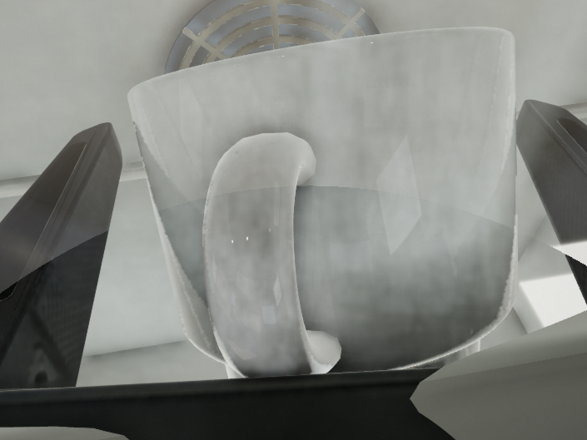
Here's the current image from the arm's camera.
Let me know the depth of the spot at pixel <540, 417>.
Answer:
0.6 inches
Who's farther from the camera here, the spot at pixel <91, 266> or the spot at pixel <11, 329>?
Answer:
The spot at pixel <91, 266>
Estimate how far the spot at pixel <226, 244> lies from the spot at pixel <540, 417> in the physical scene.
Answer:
1.4 inches
